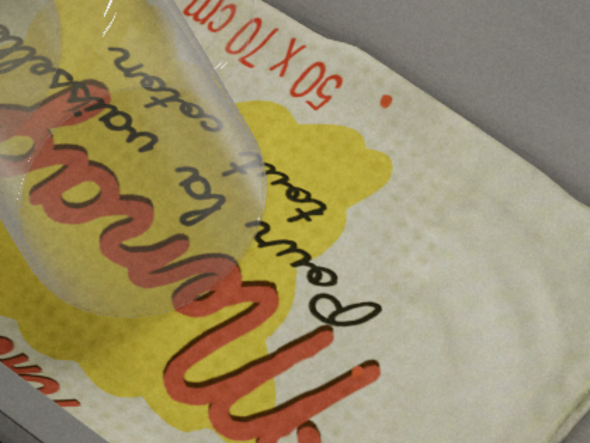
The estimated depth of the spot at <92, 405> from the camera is 108.3 centimeters.
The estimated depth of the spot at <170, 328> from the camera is 110.3 centimeters.
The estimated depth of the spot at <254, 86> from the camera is 115.1 centimeters.
